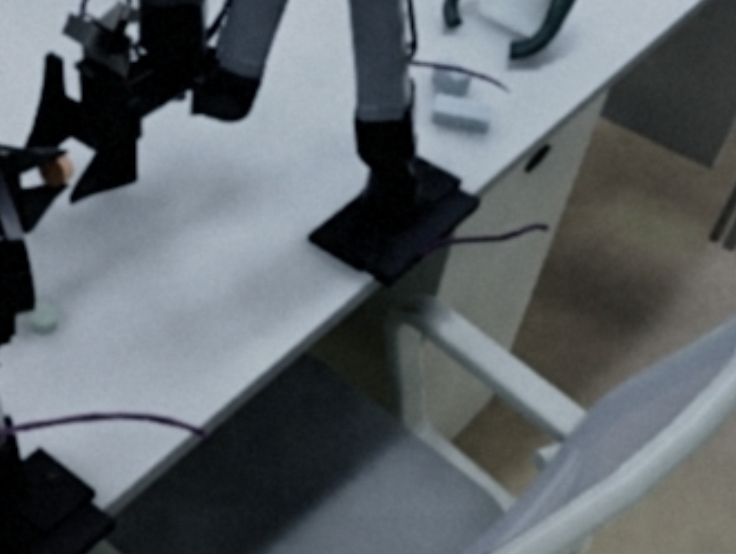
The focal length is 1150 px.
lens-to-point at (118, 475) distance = 1.04 meters.
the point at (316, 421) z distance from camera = 1.48 meters.
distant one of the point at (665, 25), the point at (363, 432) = The point at (665, 25).
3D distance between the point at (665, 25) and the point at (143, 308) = 0.95 meters.
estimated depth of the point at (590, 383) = 2.28 meters.
